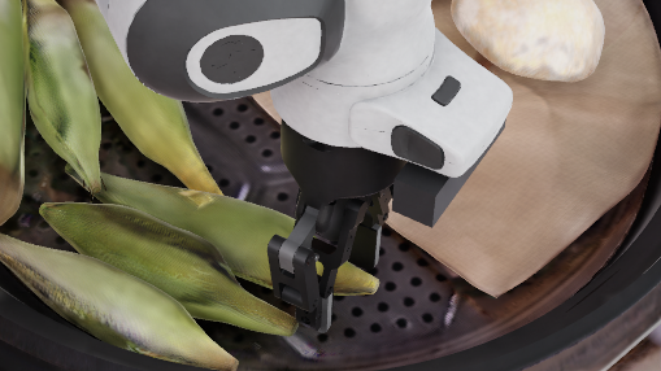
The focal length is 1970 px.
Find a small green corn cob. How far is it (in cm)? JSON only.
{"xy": [98, 230], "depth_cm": 122.3}
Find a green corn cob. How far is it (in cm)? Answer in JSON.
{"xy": [146, 309], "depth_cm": 118.3}
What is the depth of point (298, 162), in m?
1.10
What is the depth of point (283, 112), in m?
1.07
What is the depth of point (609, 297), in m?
1.20
